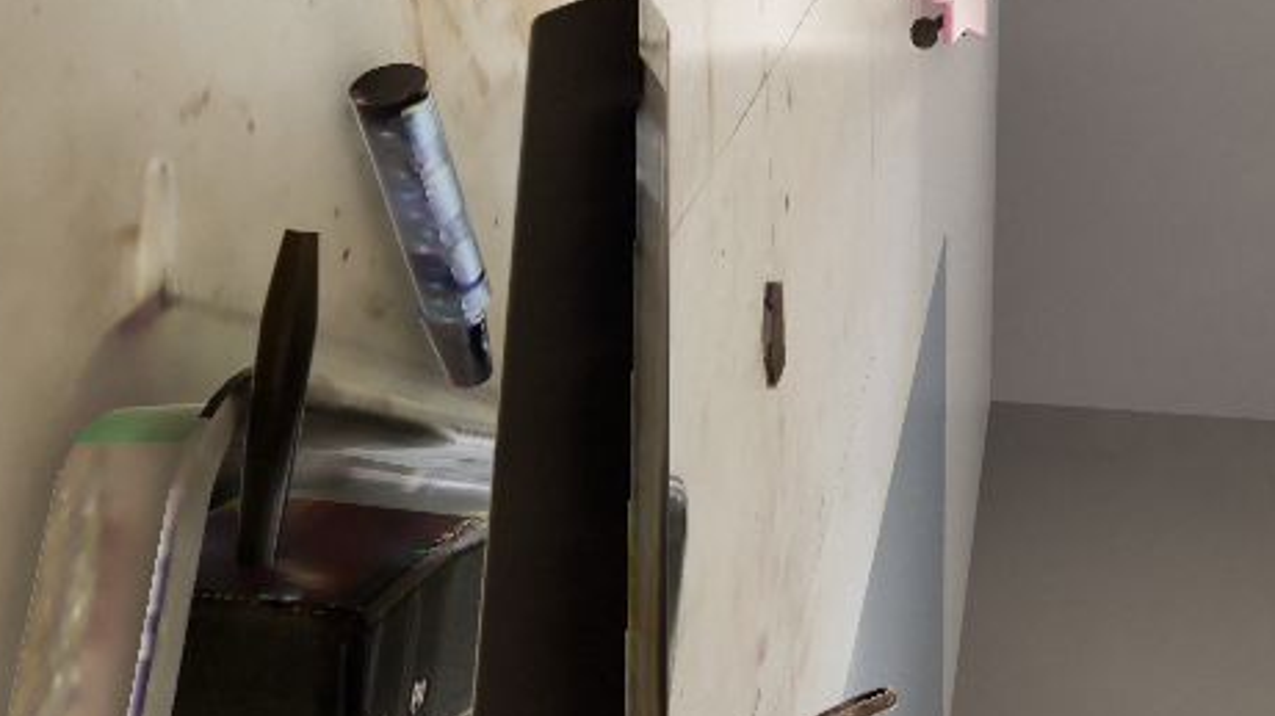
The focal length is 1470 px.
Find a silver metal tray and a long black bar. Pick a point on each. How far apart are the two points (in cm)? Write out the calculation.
Silver metal tray: pixel (114, 651), depth ≈ 34.1 cm
Long black bar: pixel (596, 424), depth ≈ 29.7 cm
Difference across the image ≈ 13.4 cm
Depth difference = 34.1 − 29.7 = 4.4 cm
Total distance = √(difference across the image² + depth difference²) = √(13.4² + 4.4²) = 14.1 cm
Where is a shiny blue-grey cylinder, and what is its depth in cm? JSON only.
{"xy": [424, 178], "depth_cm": 51.8}
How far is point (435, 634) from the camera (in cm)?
40.1
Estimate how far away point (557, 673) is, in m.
0.27
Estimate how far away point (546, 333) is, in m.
0.32
